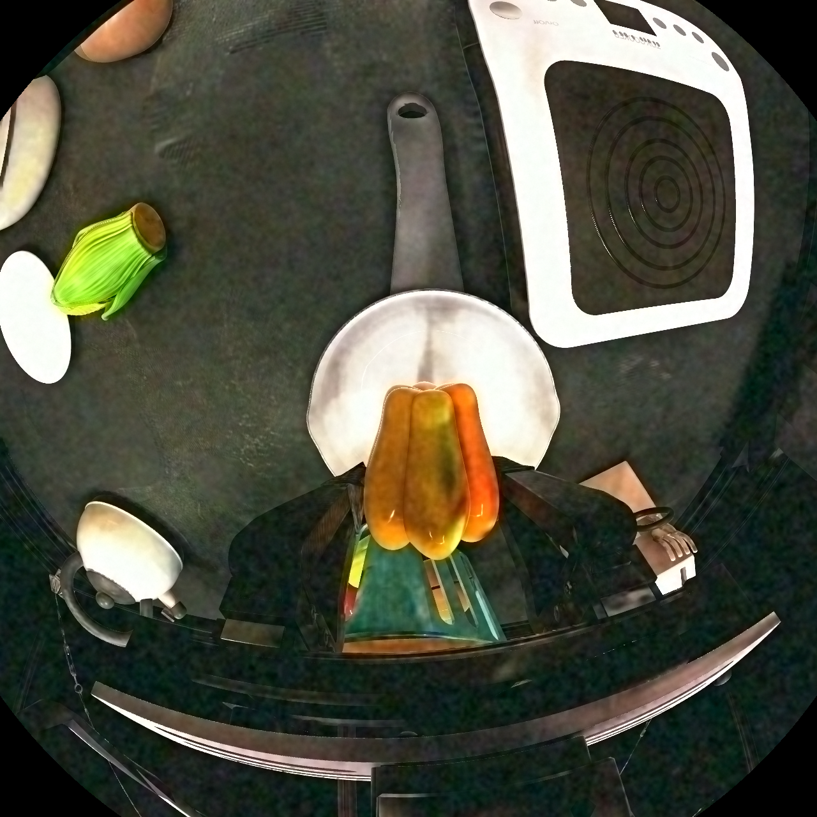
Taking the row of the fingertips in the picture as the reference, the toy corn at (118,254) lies above it.
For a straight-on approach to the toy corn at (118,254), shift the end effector 132 millimetres left and 100 millimetres up.
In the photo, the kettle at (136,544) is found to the left of the gripper.
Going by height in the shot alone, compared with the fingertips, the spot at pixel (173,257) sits higher.
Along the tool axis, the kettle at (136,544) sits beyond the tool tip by 40 millimetres.
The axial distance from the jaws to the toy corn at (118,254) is 15 millimetres.
